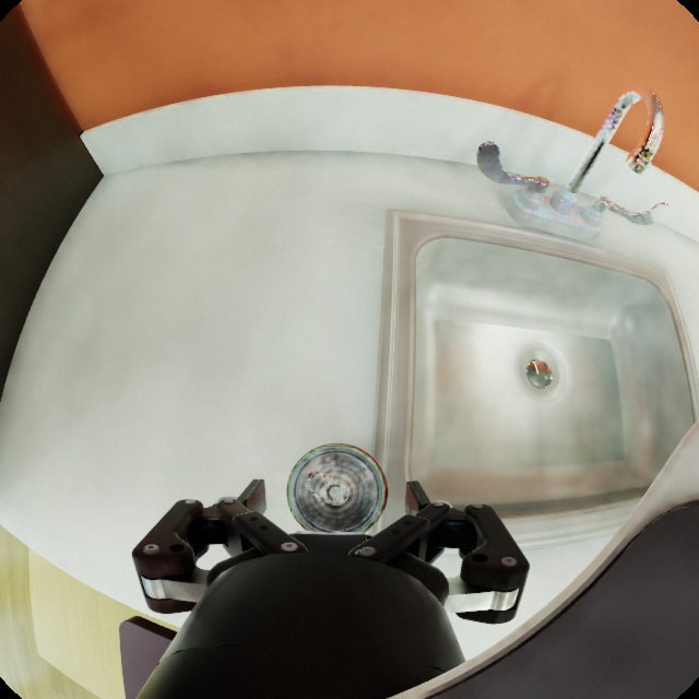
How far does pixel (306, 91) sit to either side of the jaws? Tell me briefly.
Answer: Roughly 47 millimeters to the left.
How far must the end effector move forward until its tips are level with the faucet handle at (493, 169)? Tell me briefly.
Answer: Approximately 102 millimeters.
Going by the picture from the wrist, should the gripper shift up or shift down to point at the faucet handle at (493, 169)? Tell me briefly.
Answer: Up, as the camera sees it.
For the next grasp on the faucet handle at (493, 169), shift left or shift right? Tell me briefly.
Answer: Right, that's it.
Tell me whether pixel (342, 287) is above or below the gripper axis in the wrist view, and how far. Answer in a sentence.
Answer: Nudge it 154 millimeters up.
